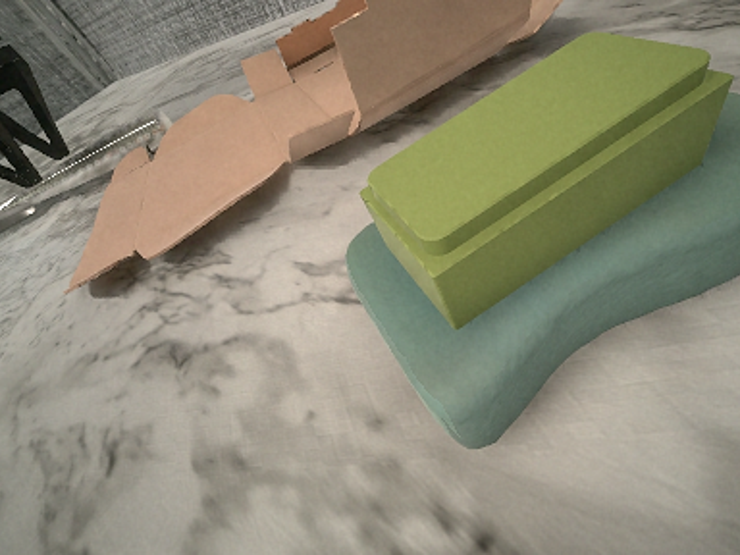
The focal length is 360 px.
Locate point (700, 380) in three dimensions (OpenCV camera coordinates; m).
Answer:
(0.072, 0.022, 0.074)

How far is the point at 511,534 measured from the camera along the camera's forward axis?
0.233 feet

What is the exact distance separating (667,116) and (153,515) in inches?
6.14

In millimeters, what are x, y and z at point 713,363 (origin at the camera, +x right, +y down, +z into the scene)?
(76, 19, 75)

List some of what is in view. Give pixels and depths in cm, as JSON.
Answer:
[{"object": "small green block", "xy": [428, 207], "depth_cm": 6.1}, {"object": "silver metal garden trowel", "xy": [93, 158], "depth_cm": 33.9}, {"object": "unfolded cardboard box", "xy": [247, 147], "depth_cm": 24.6}]

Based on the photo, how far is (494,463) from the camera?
80 mm

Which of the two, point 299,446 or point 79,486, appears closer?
point 299,446

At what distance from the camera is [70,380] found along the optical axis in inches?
6.51

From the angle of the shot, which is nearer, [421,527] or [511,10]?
[421,527]

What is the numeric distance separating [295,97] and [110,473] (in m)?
0.264

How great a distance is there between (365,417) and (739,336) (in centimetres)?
9.1

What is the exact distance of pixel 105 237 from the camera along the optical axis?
239 mm

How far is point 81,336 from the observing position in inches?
7.31

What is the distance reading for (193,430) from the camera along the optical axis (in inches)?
4.74

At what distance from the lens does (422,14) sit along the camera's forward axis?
0.144 metres

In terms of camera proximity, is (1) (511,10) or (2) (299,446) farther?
(1) (511,10)

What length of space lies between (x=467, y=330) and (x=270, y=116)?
0.255 meters

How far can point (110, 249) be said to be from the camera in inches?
8.79
